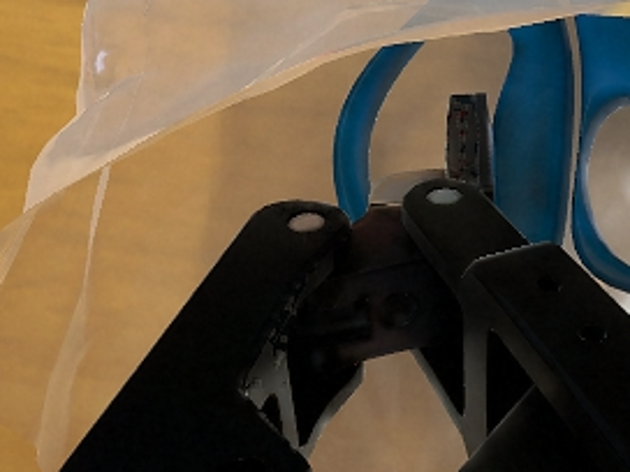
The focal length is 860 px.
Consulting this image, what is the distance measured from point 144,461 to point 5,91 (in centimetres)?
15.4

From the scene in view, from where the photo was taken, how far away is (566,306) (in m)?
0.087

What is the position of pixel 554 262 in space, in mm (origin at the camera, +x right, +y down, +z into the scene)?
(27, 3, 94)

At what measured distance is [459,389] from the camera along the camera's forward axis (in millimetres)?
117

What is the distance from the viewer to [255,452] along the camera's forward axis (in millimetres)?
81

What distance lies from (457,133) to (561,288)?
56 millimetres

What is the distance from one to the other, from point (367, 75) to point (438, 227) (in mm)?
61

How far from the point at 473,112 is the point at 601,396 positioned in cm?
8.0

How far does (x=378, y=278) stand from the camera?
0.377 ft

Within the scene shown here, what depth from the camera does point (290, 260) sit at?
10.7cm

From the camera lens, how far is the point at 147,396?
0.292 feet

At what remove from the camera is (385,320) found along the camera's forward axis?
11.9cm

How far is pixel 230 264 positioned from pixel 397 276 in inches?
0.88

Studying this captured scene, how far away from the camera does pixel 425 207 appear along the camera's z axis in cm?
11.5

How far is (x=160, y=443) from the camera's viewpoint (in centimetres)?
8.3

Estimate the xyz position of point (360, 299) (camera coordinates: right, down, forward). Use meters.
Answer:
(0.006, 0.008, 0.116)

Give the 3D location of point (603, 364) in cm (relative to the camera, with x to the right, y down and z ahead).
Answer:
(2.7, 1.2, 7.9)
